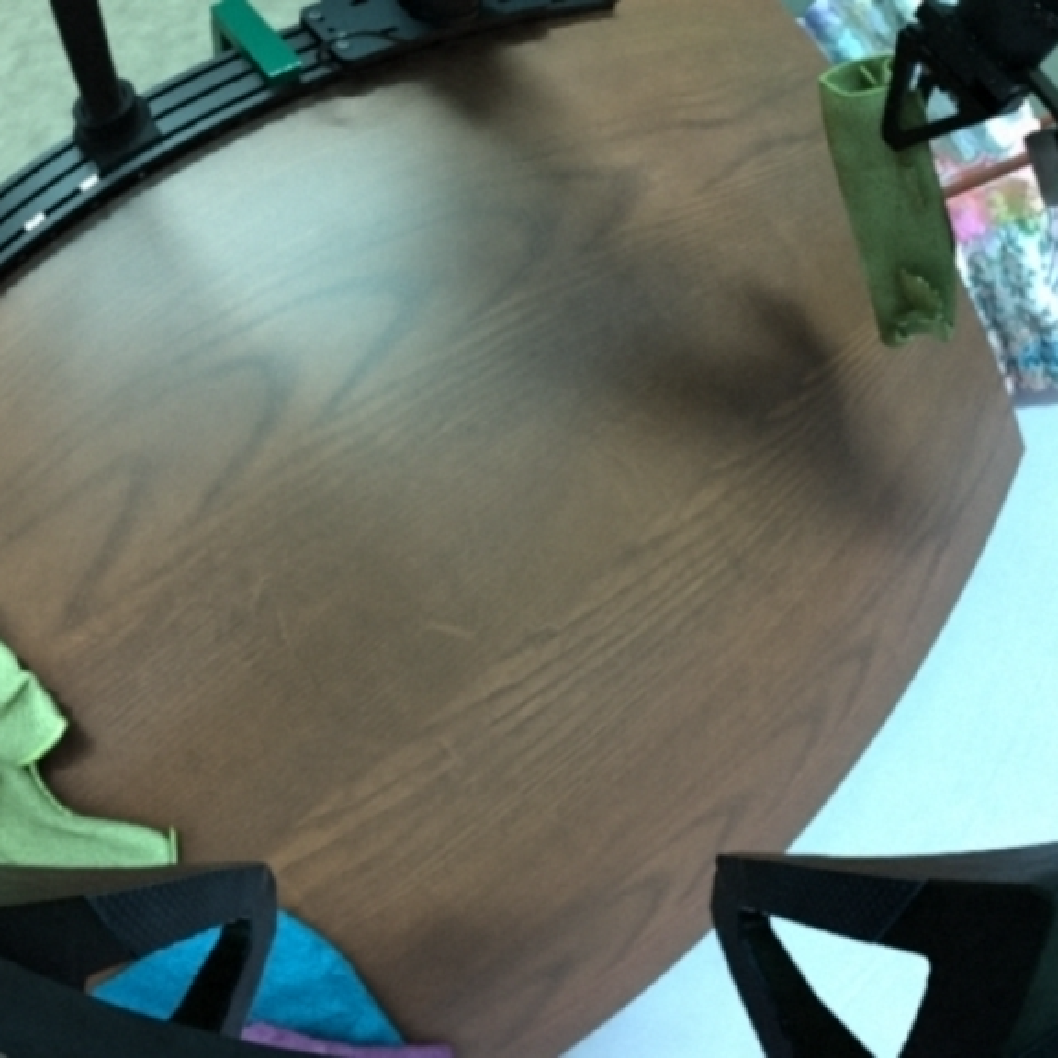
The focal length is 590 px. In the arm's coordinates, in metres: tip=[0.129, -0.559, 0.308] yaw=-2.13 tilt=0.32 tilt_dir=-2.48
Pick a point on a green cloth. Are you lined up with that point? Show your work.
Green cloth: at (919, 223)
Spot straight below the gripper: (364, 658)
Gap right in the picture ~ 0.320 m
Gap up in the picture ~ 0.277 m
Picture right, in the arm's axes = (cos(yaw), sin(yaw)) = (cos(-2.13), sin(-2.13)) = (-0.531, -0.848)
Picture up, in the arm's axes = (-sin(yaw), cos(yaw)) = (0.848, -0.531)
Move = gap right * picture right + gap up * picture up = 0.320 * (-0.531, -0.848) + 0.277 * (0.848, -0.531) = (0.065, -0.418) m
Goal = tip + move = (0.129, -0.559) + (0.065, -0.418) = (0.194, -0.977) m
Distance to move = sqrt(0.065**2 + (-0.418)**2) = 0.423 m
Lined up (within 0.02 m)? 0.423 >= 0.02, so no
